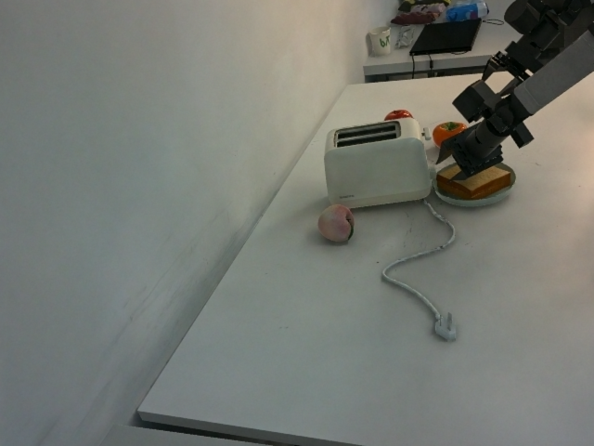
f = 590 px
straight-line distance the blue plastic package at x=483, y=11 to the white power cord at x=443, y=329 - 6 feet
camera range to the white toaster at x=390, y=158 - 4 feet
the white power cord at x=443, y=329 distance from lens - 3 feet
distance the pink peach at x=335, y=216 to the light green plate at x=490, y=199 - 1 foot
